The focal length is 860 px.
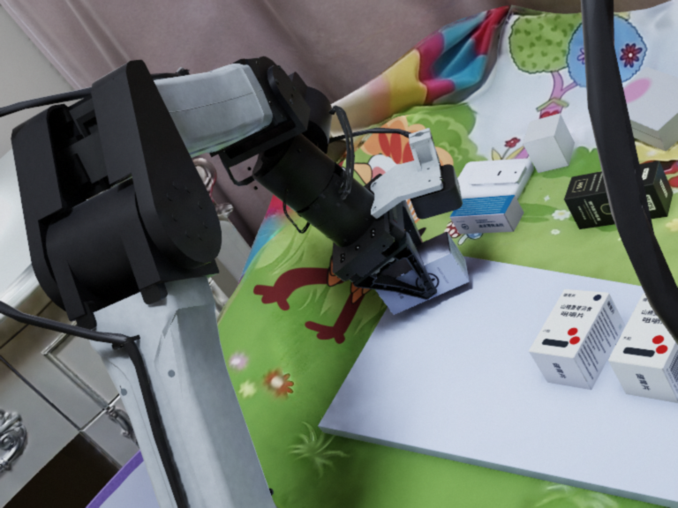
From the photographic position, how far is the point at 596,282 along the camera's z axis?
738 millimetres

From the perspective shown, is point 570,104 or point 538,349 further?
point 570,104

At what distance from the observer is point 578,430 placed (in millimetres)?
632

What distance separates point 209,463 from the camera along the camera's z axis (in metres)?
0.463

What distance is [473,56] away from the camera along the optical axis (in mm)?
1051

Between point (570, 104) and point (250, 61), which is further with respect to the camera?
point (570, 104)

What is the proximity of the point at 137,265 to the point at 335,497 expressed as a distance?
0.349 meters

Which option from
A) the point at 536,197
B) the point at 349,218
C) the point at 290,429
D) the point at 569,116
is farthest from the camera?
the point at 569,116

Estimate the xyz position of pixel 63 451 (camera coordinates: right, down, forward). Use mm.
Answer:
(-426, 306, 1330)

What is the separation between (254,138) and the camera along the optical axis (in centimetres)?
72.8

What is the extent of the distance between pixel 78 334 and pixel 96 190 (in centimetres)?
10.5

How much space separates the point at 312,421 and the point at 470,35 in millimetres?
519

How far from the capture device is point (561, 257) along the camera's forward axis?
0.806m

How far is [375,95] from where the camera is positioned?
1.018m

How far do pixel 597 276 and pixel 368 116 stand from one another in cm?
37.5

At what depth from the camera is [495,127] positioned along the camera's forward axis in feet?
3.360

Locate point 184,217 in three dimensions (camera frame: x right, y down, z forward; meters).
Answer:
(-0.086, -0.020, 0.481)
